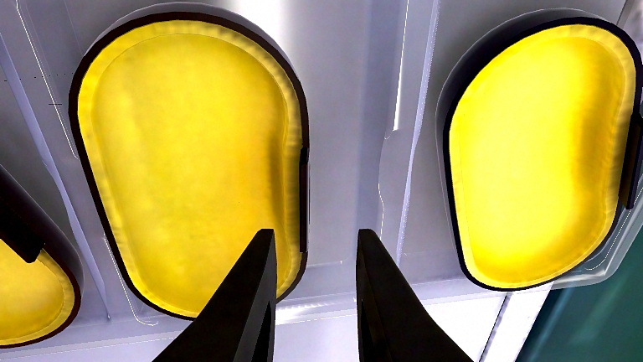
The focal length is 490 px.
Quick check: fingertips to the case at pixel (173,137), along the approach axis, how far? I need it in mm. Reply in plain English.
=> Along where the gripper points, the separation between its tips and the case at pixel (173,137) is 15 mm.
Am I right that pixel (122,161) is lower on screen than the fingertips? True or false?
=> False.
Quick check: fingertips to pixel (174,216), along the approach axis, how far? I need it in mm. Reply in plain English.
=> Along where the gripper points, the separation between its tips and pixel (174,216) is 14 mm.
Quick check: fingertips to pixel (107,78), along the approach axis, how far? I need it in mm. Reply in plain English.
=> Along where the gripper points, the separation between its tips and pixel (107,78) is 10 mm.
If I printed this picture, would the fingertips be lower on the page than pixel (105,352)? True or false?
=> False.
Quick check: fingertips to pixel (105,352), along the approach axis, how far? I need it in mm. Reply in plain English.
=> Along where the gripper points, the separation between its tips and pixel (105,352) is 14 mm.
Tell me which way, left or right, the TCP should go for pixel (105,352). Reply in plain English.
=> With respect to the fingers, pixel (105,352) is located on the left.
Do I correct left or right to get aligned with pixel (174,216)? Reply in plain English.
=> Pixel (174,216) is positioned to the gripper's left.
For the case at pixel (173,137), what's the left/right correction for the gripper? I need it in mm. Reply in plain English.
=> The lateral offset of the case at pixel (173,137) from the gripper fingertips is 31 mm to the left.
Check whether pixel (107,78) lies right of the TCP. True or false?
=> false
